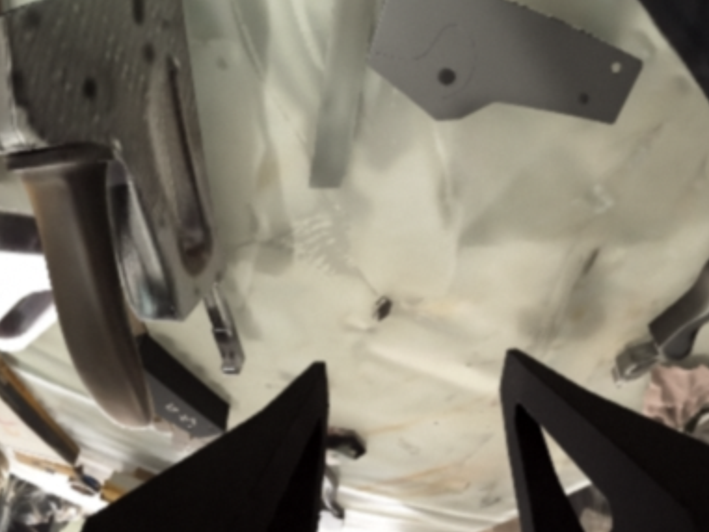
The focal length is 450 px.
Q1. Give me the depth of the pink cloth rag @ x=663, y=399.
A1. 286mm from the camera.

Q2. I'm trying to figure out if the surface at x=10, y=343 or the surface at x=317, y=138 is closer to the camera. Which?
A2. Should be the surface at x=317, y=138.

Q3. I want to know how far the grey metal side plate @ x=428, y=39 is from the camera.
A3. Somewhere near 131mm.

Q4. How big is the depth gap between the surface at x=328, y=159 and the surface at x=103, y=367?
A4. Around 58mm, I think.

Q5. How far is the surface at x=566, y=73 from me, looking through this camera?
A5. Roughly 133mm.

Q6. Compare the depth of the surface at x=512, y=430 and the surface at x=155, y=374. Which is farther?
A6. I think the surface at x=155, y=374.

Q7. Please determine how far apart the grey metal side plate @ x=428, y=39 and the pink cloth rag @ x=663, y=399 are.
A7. They're about 325mm apart.

